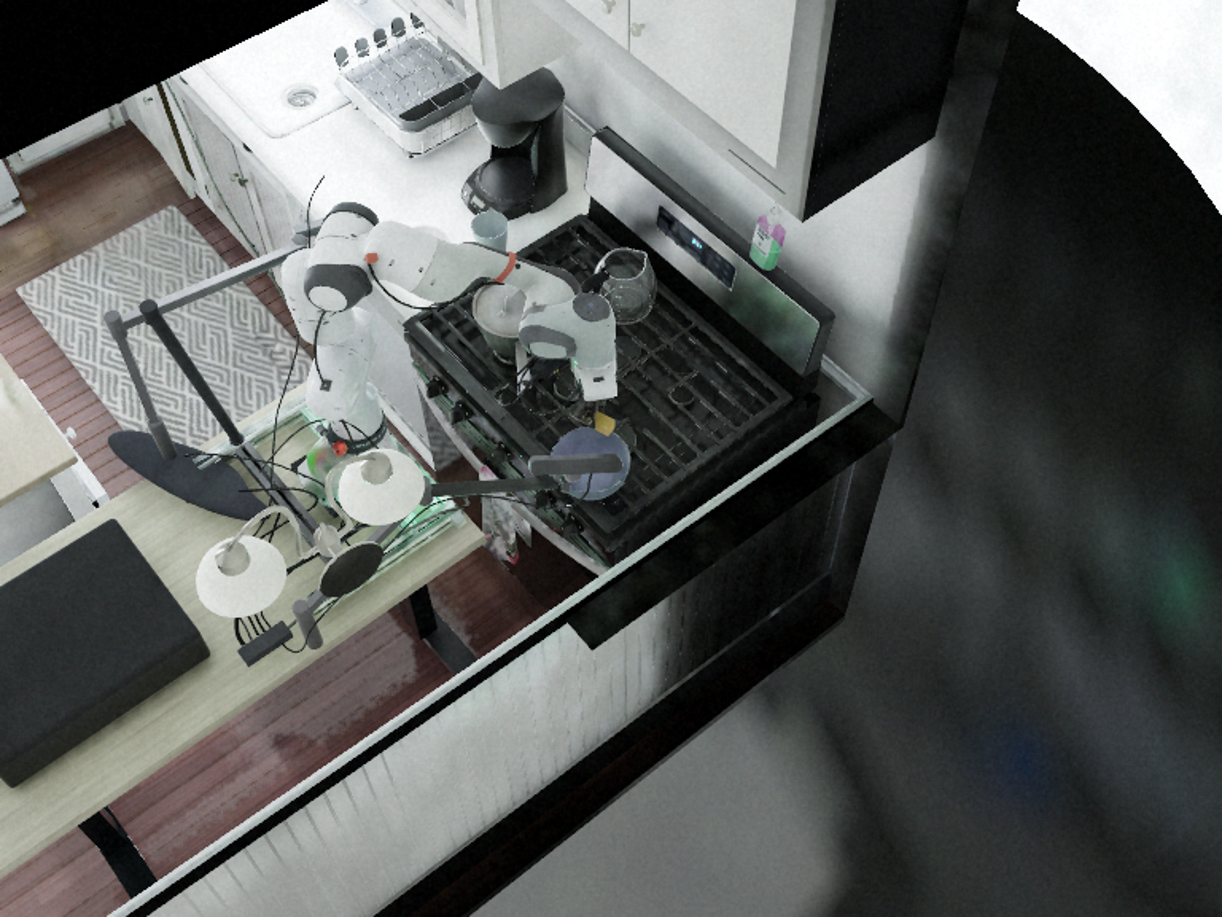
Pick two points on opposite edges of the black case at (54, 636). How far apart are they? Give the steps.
Physical span ≈ 37.1 cm
Edges: (14, 576), (112, 722)
Span in pixels = √((112 − 14)² + (722 − 576)²) = 176 px
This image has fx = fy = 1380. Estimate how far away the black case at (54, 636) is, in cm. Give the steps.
Distance from the camera = focal length × physical span / span in pixels = 1380 × 37.1 / 176 = 290.9 cm
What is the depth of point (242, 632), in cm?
286.9
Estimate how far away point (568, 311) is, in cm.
252.0
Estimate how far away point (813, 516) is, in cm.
339.0
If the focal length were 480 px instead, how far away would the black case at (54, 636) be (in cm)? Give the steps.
Distance from the camera = focal length × physical span / span in pixels = 480 × 37.1 / 176 = 101.2 cm
